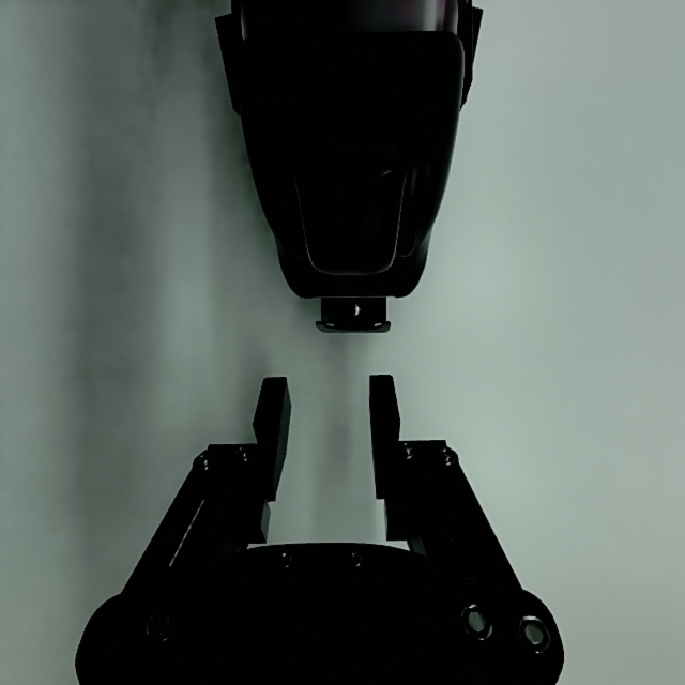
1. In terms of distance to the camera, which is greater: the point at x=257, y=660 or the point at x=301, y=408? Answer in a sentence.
The farther one is the point at x=301, y=408.
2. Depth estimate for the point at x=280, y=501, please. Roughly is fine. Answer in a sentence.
Its depth is about 18 centimeters.
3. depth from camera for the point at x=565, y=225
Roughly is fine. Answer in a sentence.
The point at x=565, y=225 sits about 18 centimeters away.
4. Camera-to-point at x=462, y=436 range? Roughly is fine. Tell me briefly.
18 centimeters.
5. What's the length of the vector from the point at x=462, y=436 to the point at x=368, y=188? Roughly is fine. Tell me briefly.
~13 centimeters
